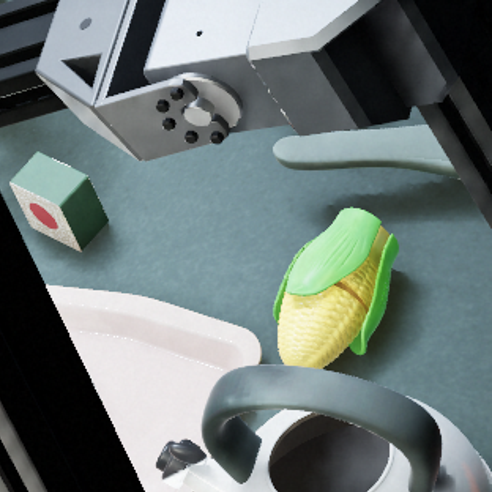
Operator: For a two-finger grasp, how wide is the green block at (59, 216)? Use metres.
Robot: 0.05 meters
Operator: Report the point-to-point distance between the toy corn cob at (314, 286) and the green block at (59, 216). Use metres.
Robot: 0.16 meters
